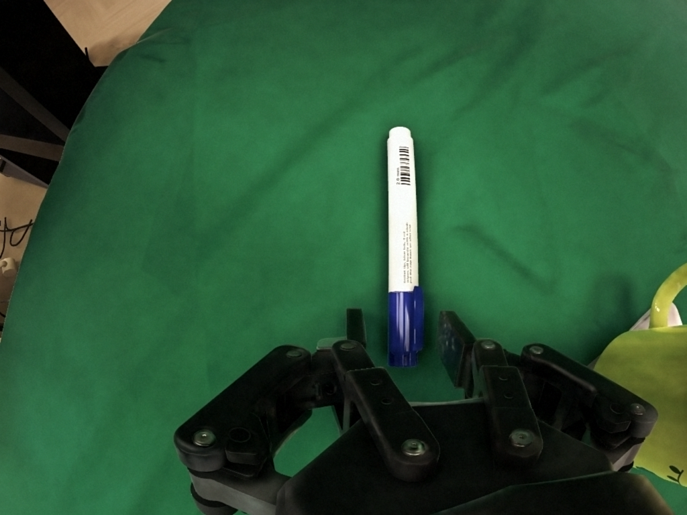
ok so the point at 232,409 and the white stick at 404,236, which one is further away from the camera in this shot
white stick at 404,236

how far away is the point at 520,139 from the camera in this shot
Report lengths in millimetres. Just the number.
204

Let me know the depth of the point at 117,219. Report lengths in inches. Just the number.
7.5

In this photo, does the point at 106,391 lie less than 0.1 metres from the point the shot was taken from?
no

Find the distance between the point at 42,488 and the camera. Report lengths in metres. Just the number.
0.150

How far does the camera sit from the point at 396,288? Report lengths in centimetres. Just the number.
17.2

